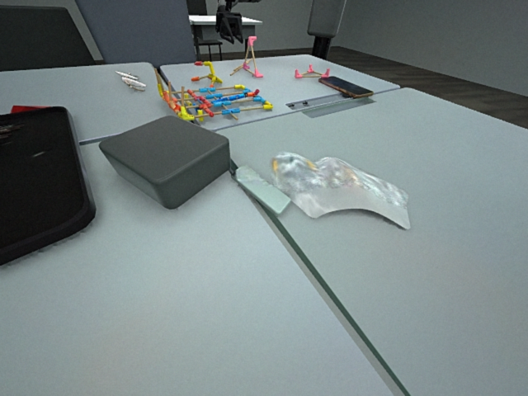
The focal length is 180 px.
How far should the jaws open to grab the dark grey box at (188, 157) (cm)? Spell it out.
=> Twelve centimetres.
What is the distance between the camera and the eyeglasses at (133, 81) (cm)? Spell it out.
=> Forty-seven centimetres.
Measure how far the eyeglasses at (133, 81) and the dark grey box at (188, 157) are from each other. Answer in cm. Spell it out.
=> Forty-four centimetres.
